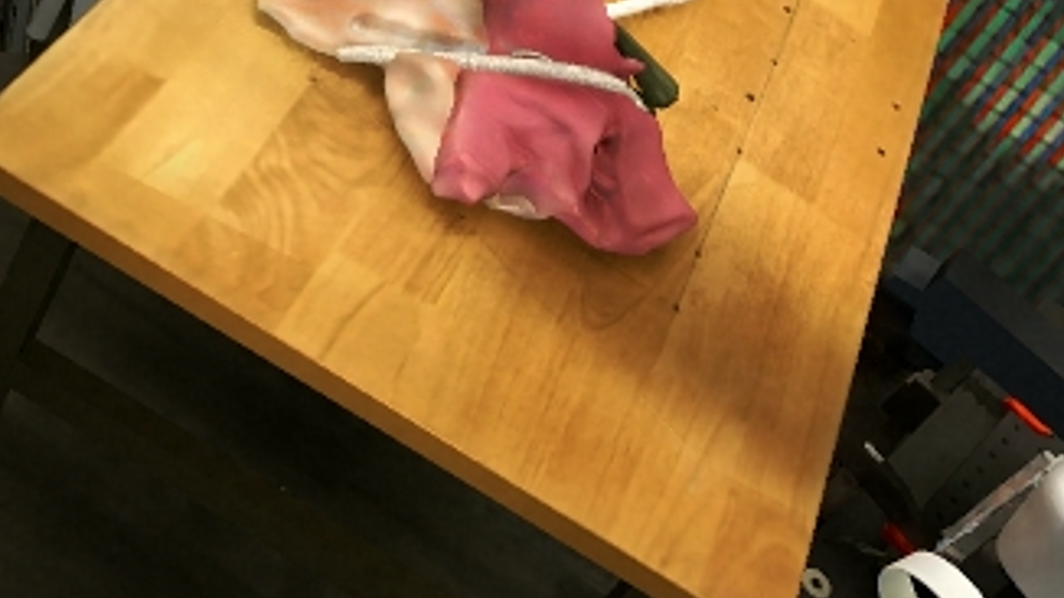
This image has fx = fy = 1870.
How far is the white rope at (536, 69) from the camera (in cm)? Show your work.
Actual size ≈ 13.0 cm
Edge pixels: (459, 52), (636, 93)
Size in the image = √((636 − 459)² + (93 − 52)²) = 182 px
Depth = focal length × actual size ÷ size in the image = 1870 × 13.0 ÷ 182 = 133.6 cm
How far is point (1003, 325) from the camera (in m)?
0.79
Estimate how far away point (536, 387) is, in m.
1.22
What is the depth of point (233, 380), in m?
2.24
